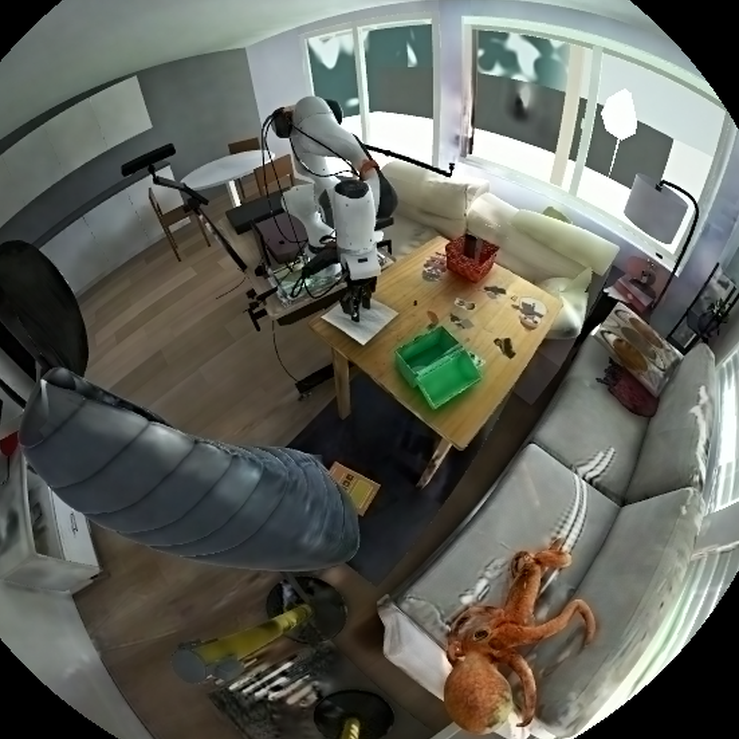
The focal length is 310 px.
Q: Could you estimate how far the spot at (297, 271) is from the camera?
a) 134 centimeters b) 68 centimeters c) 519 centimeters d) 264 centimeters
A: a
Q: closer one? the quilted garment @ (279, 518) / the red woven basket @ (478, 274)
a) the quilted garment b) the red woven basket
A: a
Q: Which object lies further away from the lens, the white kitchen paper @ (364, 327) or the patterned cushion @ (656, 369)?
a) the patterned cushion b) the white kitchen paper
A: a
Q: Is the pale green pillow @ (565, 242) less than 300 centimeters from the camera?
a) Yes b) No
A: a
